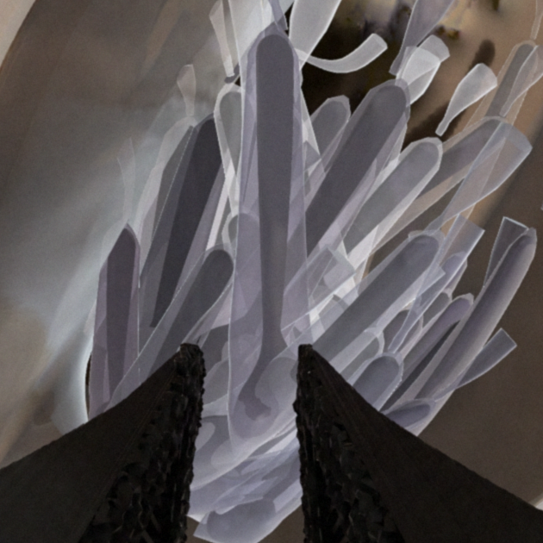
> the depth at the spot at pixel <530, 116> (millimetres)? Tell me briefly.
Depth: 166 mm.
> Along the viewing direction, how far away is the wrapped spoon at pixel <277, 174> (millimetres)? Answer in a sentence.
That's 99 mm.
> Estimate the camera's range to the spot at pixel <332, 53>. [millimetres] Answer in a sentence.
The camera is 157 mm from the spot at pixel <332, 53>.
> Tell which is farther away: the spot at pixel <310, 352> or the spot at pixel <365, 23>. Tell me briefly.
Probably the spot at pixel <365, 23>.
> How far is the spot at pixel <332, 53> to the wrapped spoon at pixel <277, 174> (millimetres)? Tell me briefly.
Roughly 104 mm in a straight line.
